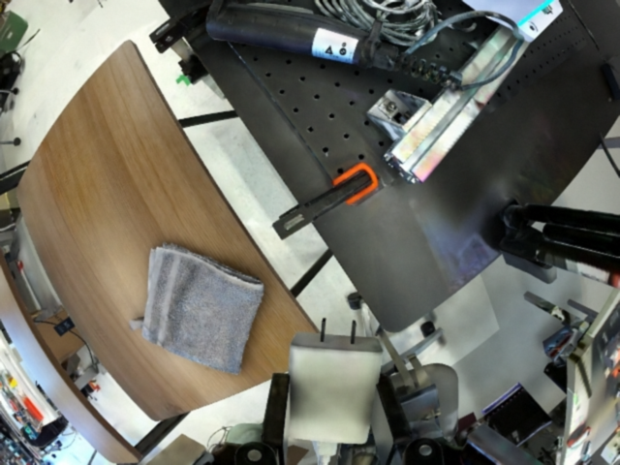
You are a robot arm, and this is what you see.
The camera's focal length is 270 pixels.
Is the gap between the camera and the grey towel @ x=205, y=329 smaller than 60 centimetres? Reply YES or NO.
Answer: YES
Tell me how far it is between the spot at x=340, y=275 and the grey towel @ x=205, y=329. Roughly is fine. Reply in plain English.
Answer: It comes to 79 centimetres.
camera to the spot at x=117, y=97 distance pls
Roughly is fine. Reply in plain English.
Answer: 32 centimetres from the camera.
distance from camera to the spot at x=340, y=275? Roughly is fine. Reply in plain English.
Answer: Roughly 109 centimetres.
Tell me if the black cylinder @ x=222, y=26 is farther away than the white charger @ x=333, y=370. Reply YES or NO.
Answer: YES
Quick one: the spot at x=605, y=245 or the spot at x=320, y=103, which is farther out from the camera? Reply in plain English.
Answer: The spot at x=320, y=103 is farther.
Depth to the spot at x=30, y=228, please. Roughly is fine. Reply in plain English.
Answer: Its depth is about 35 centimetres.
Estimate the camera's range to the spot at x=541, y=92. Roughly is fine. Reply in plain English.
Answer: Roughly 24 centimetres.
